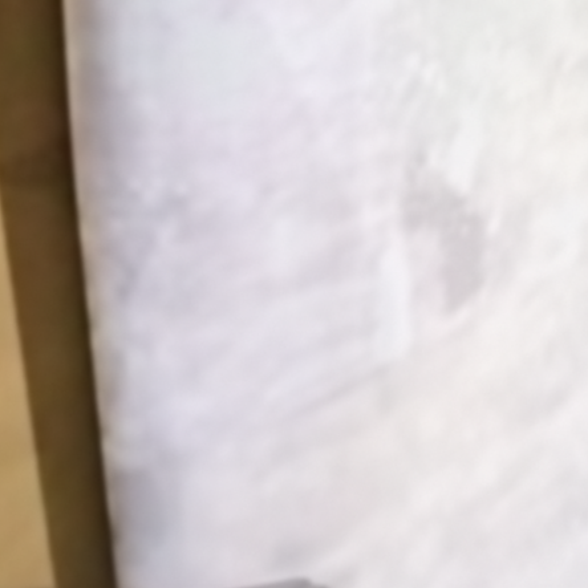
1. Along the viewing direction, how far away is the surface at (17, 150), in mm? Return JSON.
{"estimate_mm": 106}
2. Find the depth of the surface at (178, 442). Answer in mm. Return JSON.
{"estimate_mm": 108}
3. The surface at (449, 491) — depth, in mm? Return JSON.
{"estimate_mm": 133}
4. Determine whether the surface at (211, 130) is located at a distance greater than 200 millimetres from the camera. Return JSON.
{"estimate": false}
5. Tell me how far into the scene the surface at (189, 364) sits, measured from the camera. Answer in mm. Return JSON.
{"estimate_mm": 104}
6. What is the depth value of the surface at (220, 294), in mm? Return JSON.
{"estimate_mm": 102}
